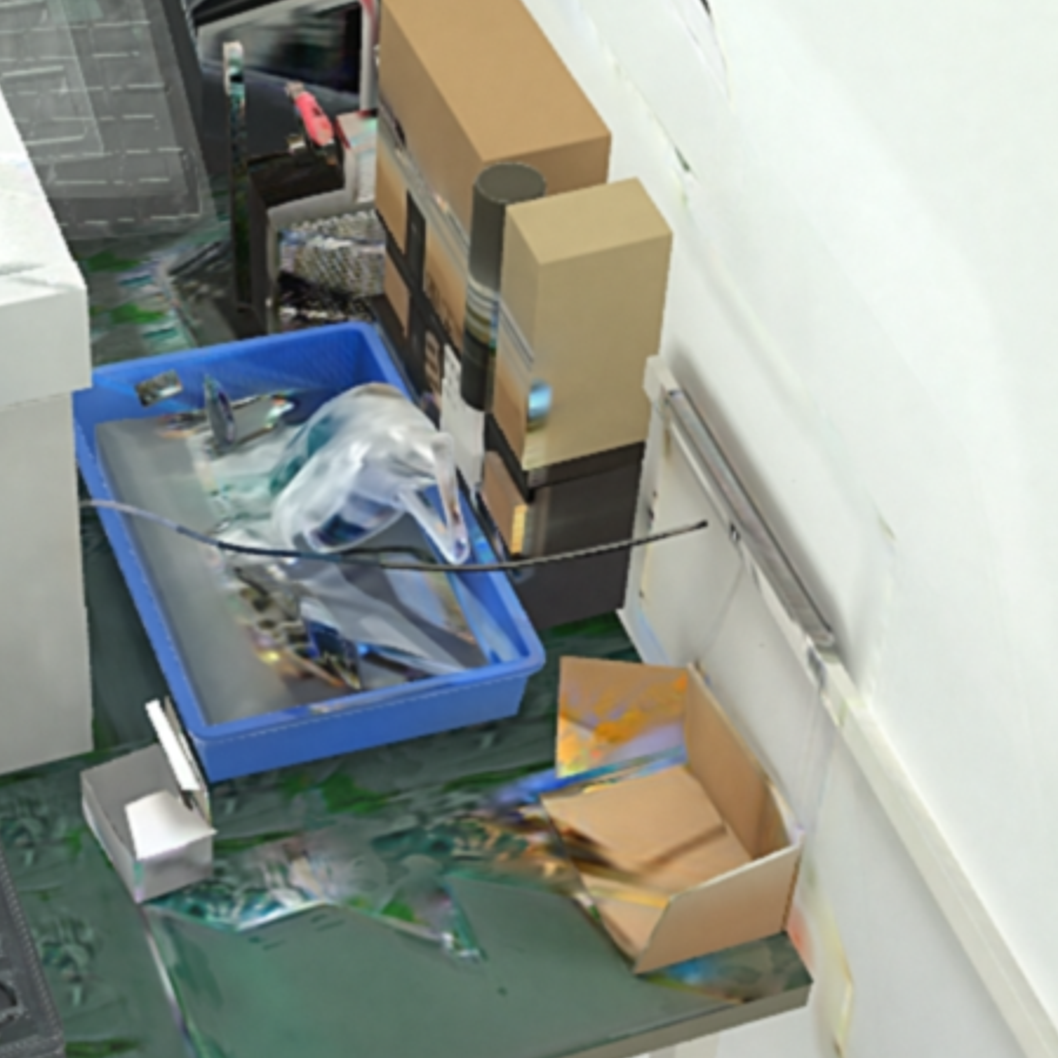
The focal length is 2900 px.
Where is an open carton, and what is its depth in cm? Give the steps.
Location: (720, 866)
Edges: (590, 658), (739, 945)
Apparent span = √((739 − 590)² + (945 − 658)²) = 323 px
Actual span ≈ 25.8 cm
Distance = focal length × actual span ÷ apparent span = 2900 × 25.8 ÷ 323 = 231.6 cm
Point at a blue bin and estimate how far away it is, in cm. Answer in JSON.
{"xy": [285, 727], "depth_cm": 225.2}
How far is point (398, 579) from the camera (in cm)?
241.4
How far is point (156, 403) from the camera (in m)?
2.512
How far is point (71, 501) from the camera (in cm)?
209.7
